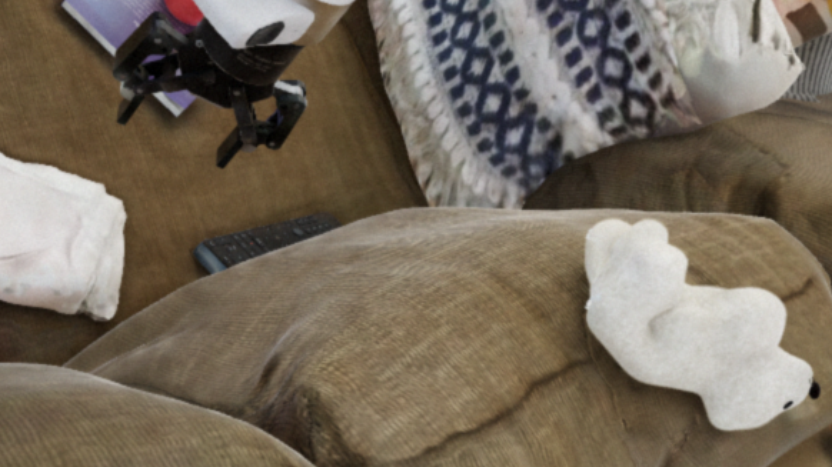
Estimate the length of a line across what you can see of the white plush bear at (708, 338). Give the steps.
Actual size ≈ 17.4 cm
Opposite edges: (584, 260), (804, 399)
Size in the image = √((804 − 584)² + (399 − 260)²) = 260 px
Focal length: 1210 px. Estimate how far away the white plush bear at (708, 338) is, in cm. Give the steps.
Distance from the camera = focal length × actual size ÷ size in the image = 1210 × 17.4 ÷ 260 = 81.0 cm
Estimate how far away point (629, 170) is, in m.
1.192
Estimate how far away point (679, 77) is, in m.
1.132
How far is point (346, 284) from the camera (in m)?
0.852
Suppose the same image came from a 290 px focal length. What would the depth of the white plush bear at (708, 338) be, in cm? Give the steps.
Distance from the camera = focal length × actual size ÷ size in the image = 290 × 17.4 ÷ 260 = 19.4 cm
